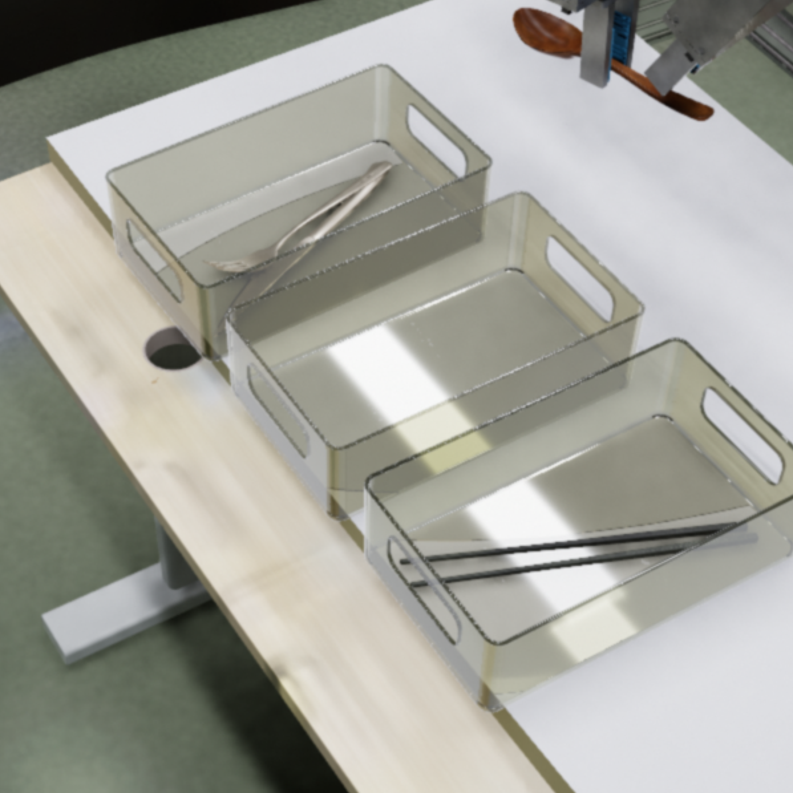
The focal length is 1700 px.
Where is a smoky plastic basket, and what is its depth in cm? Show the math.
Position in the image: (648, 416)
Edges: (402, 609), (767, 419)
Apparent size = √((767 − 402)² + (609 − 419)²) = 411 px
True size ≈ 27.5 cm
Depth = focal length × true size / apparent size = 1700 × 27.5 / 411 = 113.7 cm
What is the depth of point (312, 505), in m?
1.197
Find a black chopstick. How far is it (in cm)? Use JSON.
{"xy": [687, 531], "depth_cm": 114.3}
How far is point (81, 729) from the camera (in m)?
1.789
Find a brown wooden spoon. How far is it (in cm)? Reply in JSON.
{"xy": [550, 32], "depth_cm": 133.3}
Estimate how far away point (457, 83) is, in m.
1.468
